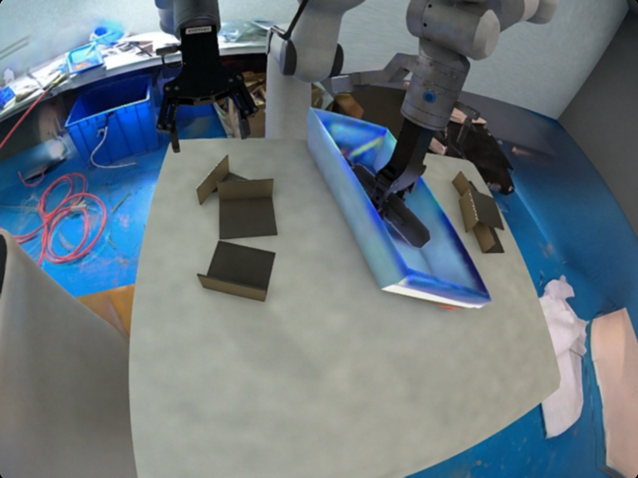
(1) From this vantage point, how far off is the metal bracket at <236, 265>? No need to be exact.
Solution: About 0.34 m
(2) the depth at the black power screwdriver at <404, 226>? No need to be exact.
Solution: About 0.36 m
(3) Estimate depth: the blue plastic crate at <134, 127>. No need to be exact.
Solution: About 1.24 m
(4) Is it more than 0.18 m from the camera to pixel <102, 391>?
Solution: Yes
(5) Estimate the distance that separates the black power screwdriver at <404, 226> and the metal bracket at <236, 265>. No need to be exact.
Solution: About 0.23 m
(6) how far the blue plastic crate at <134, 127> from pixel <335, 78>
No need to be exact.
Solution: About 1.49 m
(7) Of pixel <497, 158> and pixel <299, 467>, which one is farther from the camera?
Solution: Pixel <497, 158>
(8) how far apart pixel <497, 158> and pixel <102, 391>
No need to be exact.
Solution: About 2.32 m
